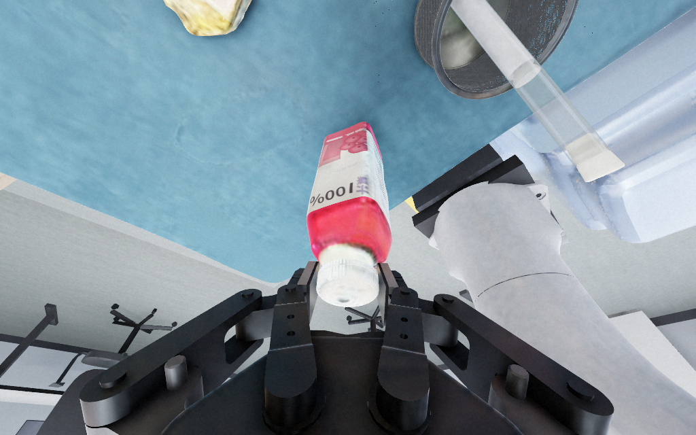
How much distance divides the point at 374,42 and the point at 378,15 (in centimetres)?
2.1

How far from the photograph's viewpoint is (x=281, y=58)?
244mm

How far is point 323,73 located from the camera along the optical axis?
0.253 metres

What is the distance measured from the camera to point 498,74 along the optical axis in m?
0.199

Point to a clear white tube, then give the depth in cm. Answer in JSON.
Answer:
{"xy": [480, 13], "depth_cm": 17.5}

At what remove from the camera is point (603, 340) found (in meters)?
0.192

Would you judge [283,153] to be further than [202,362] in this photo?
Yes

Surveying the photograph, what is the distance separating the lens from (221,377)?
3.41 inches

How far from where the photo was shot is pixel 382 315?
0.417 ft

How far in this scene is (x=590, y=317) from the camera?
20.8 centimetres

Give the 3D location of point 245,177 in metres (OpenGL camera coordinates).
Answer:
(-0.156, 0.060, -0.352)

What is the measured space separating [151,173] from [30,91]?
13.6 centimetres

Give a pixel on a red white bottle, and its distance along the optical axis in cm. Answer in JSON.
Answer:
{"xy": [353, 181], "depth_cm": 17.2}

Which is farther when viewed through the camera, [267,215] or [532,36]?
[267,215]

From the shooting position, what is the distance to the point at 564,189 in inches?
16.87

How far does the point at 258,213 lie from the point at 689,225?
69.5 centimetres

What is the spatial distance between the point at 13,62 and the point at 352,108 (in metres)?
0.369

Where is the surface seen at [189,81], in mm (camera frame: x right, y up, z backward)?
(-179, 153, -261)

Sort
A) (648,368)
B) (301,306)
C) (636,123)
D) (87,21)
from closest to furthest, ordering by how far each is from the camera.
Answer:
(301,306) → (648,368) → (87,21) → (636,123)
